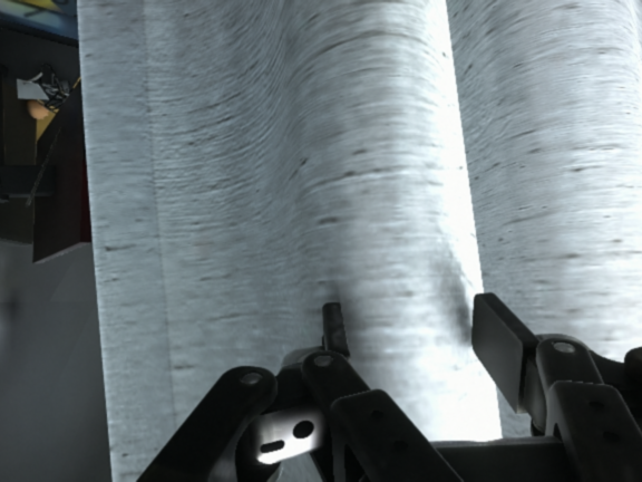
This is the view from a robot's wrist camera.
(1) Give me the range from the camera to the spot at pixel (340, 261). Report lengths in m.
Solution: It's 0.162 m away.
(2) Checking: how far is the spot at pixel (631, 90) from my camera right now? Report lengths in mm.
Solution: I'd say 256 mm.
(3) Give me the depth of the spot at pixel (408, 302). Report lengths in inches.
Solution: I'd estimate 6.1 in.
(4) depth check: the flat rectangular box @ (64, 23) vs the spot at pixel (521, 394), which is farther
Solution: It's the flat rectangular box @ (64, 23).
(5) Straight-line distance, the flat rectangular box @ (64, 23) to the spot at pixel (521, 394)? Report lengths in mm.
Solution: Just about 1323 mm.
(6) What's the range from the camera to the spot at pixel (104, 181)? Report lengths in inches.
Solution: It's roughly 10.5 in from the lens.
